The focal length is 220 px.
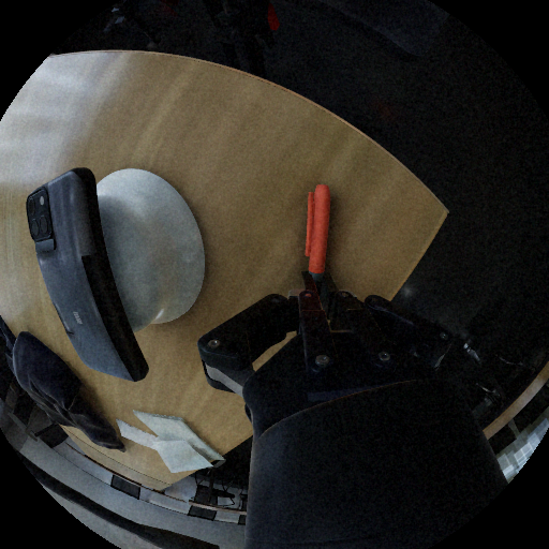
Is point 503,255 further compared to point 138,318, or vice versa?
point 503,255

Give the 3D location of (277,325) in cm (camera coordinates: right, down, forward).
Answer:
(0.2, 2.9, 12.2)

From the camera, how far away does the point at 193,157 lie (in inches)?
5.33

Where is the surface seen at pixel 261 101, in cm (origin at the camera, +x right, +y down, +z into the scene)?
(-0.9, -12.2, 11.9)

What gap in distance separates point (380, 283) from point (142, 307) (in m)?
0.187

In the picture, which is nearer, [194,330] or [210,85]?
[210,85]

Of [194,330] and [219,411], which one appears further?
[219,411]

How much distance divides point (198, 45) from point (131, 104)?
1.000 metres

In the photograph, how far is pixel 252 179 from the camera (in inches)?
5.64

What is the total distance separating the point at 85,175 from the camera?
7.2cm

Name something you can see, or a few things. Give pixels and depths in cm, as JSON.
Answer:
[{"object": "paper towel", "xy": [153, 420], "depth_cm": 28.1}, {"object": "phone", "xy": [70, 258], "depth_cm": 8.5}, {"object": "white paper", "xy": [128, 428], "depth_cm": 32.6}]

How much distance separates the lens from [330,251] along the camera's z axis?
0.538 feet

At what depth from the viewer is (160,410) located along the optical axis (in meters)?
0.273

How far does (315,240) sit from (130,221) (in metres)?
0.123

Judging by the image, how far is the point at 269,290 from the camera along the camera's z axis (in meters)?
0.178

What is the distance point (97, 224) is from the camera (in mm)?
86

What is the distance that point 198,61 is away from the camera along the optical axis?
0.333 feet

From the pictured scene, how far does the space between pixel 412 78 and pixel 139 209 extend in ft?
4.014
